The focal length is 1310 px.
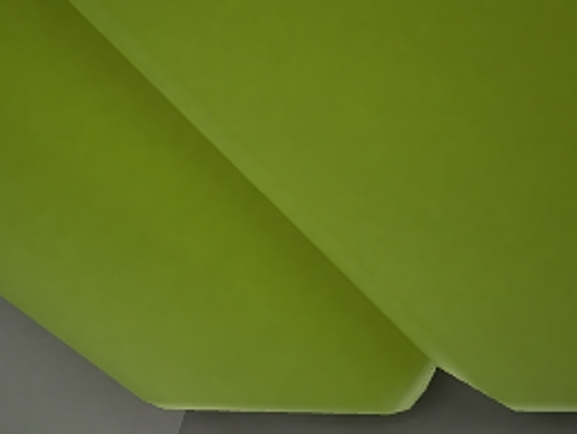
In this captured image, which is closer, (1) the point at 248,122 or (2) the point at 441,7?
(2) the point at 441,7

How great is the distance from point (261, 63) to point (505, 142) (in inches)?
0.98

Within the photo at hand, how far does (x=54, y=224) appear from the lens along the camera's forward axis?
0.170 meters

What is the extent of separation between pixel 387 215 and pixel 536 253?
0.017 metres

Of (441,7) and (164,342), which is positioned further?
(164,342)

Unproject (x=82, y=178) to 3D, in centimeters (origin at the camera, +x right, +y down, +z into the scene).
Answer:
(-2.5, -0.5, 15.6)

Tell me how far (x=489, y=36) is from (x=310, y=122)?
25 mm

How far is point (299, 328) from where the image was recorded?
0.590 feet

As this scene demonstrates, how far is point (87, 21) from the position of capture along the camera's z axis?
14.2 cm

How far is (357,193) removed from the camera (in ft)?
0.471

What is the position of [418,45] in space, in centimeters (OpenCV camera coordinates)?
(1.2, -1.5, 11.8)

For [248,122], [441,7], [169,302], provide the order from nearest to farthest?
[441,7] < [248,122] < [169,302]

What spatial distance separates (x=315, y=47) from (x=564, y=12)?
2.4 cm

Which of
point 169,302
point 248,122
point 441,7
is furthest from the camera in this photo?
point 169,302

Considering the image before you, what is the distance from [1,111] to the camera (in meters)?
0.147

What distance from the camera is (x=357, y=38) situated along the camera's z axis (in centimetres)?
11.9

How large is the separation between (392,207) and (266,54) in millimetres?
27

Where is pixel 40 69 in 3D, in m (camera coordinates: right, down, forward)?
(-0.027, -0.016, 0.142)

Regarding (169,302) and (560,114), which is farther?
(169,302)

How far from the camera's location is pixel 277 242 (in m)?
0.170

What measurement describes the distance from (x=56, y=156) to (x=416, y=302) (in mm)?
48

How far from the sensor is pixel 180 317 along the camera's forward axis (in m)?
0.185

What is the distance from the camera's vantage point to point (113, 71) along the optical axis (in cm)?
14.7
